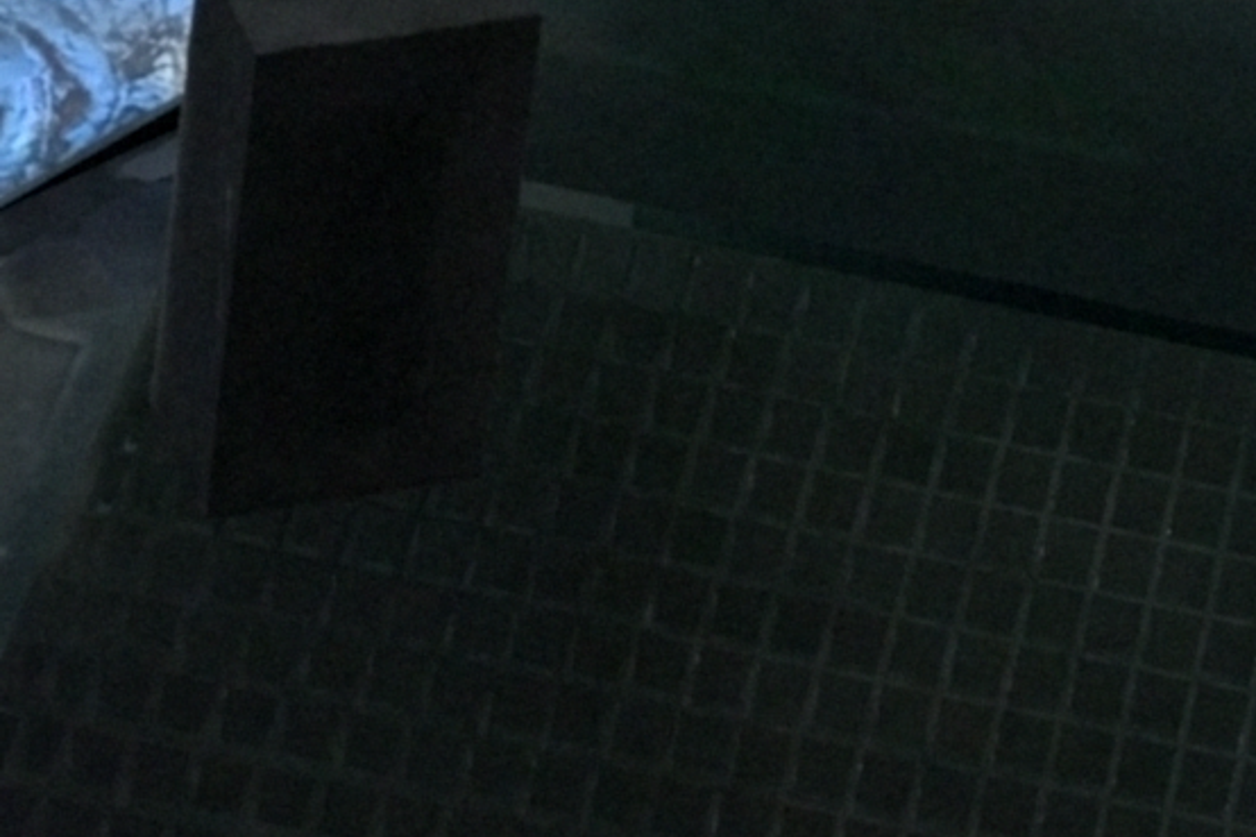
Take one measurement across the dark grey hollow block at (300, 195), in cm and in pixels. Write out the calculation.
Physical span ≈ 17.7 cm
Edge pixels: (174, 181), (516, 219)
Apparent span = √((516 - 174)² + (219 - 181)²) = 344 px
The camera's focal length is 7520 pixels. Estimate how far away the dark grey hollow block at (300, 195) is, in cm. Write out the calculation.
Depth = focal length · physical span / apparent span = 7520 · 17.7 / 344 = 386.9 cm
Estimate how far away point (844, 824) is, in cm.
378.9
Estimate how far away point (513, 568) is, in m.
3.95
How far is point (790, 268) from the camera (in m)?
4.17
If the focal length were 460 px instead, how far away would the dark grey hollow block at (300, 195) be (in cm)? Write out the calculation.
Depth = focal length · physical span / apparent span = 460 · 17.7 / 344 = 23.7 cm
